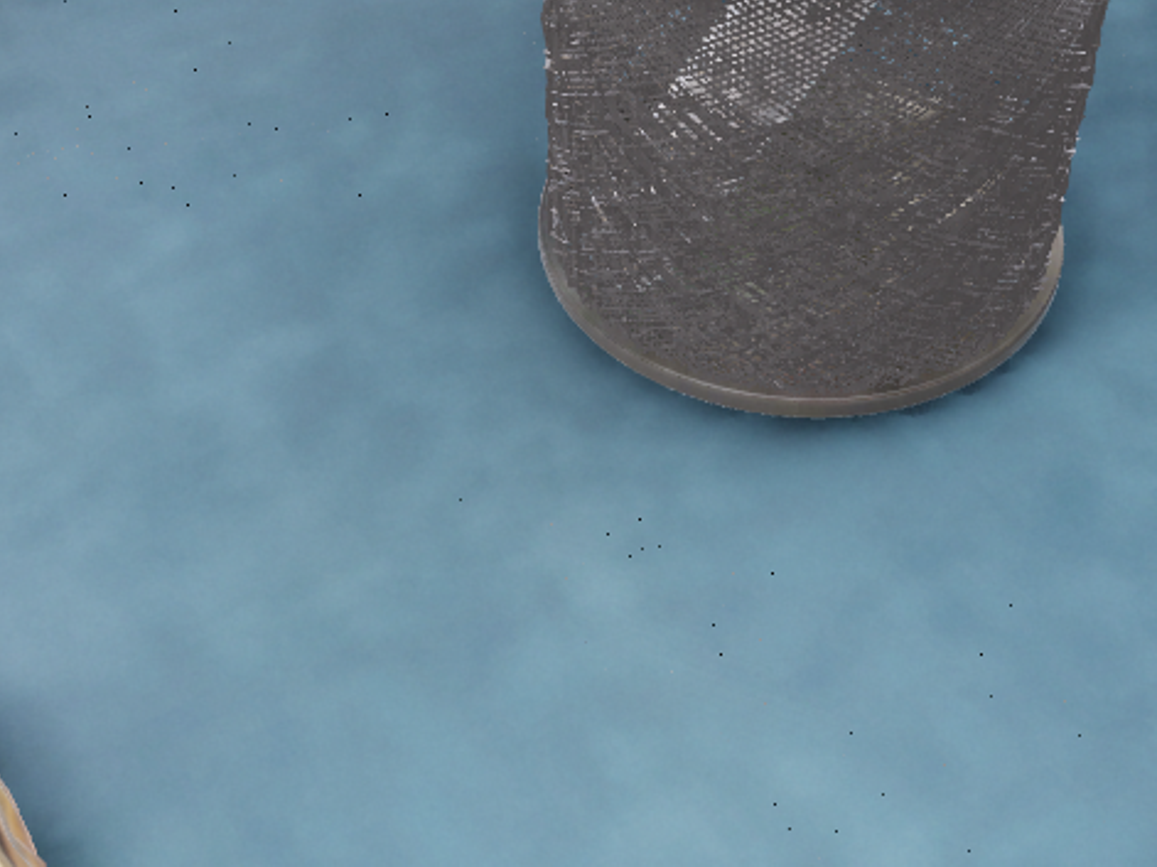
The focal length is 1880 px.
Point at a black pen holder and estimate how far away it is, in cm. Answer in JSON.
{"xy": [964, 254], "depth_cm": 27.5}
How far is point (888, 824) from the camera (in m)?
0.242
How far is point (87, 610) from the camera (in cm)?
27.7
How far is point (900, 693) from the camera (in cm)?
25.5
